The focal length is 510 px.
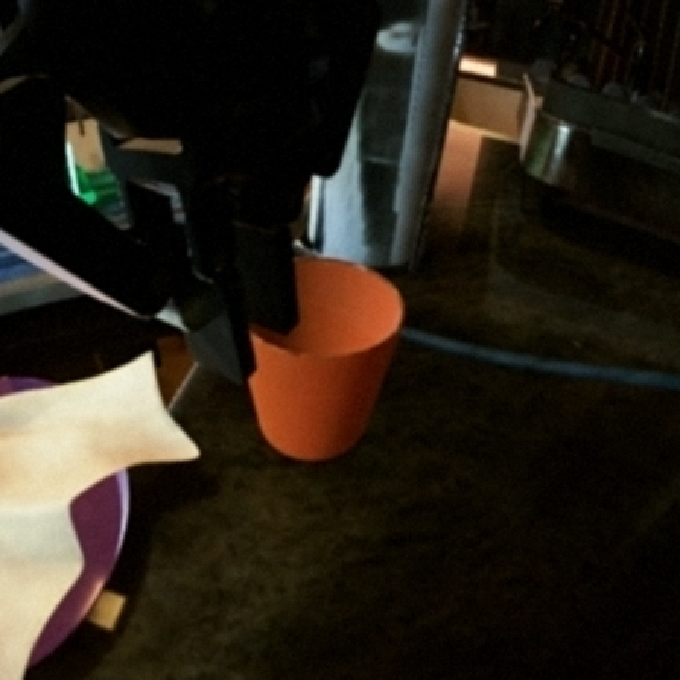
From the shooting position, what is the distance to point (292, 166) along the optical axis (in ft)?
0.42

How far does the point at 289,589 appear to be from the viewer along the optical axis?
8.10 inches

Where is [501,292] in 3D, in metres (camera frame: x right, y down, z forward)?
(0.132, -0.040, 0.402)

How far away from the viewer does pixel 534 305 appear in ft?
1.29

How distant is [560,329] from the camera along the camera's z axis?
1.219ft

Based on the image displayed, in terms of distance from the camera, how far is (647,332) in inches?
15.07

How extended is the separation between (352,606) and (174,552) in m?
0.09

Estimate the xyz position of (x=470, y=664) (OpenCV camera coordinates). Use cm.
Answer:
(5.6, 13.8, 18.2)

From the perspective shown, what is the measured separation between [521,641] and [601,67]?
64.98 inches

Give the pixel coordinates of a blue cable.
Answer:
(635, 378)

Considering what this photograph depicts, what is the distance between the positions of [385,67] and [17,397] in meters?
0.30

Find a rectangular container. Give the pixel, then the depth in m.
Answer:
(653,140), 0.399 m

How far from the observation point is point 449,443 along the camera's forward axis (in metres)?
0.28

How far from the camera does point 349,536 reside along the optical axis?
22.9 cm

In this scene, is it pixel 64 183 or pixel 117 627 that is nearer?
pixel 64 183

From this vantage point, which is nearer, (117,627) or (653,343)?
(117,627)

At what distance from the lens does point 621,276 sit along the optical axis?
1.486ft

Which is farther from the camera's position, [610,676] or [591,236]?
[591,236]

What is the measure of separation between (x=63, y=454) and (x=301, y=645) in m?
0.15
